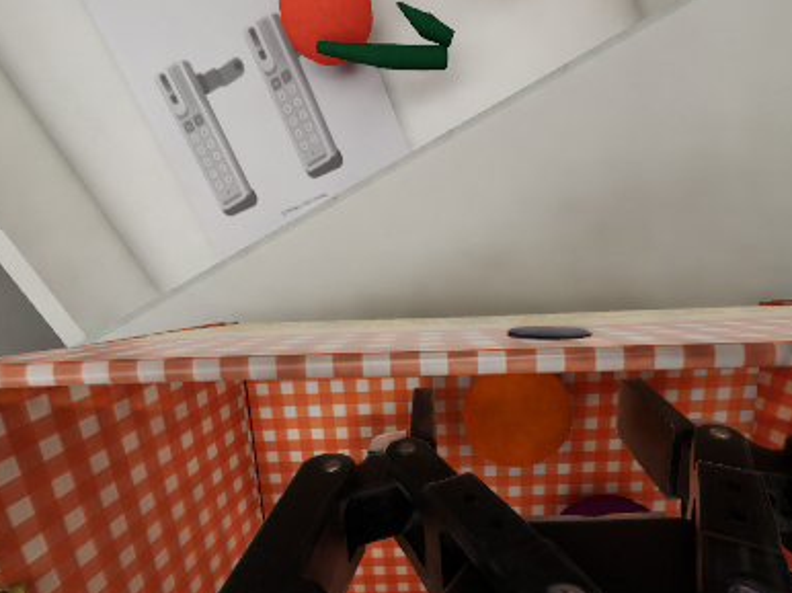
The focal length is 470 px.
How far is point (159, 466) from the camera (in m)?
0.150
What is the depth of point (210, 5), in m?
0.289
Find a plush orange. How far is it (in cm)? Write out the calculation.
Location: (516, 431)
Opposite edges: (464, 420), (571, 420)
Size in the image = 571 - 464 = 107 px
Actual size ~ 3.9 cm
Distance = focal length * actual size / size in the image = 470 * 3.9 / 107 = 17.1 cm
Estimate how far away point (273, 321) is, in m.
0.188
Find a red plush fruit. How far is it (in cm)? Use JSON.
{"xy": [343, 13], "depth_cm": 25.1}
